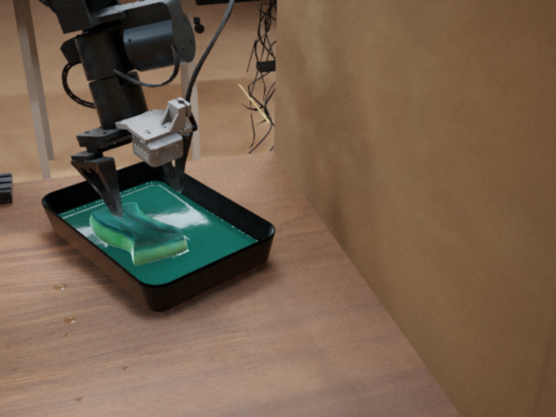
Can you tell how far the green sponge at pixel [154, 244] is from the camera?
Around 86.4 centimeters.

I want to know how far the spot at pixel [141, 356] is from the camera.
Around 75.0 centimeters.

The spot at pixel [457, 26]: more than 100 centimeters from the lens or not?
Nope.

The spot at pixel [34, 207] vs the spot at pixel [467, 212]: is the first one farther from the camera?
Yep.

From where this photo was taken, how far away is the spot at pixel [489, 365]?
Around 61.9 centimeters.

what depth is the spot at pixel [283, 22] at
Around 102.4 centimeters.

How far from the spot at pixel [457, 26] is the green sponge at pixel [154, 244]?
Around 43.8 centimeters.

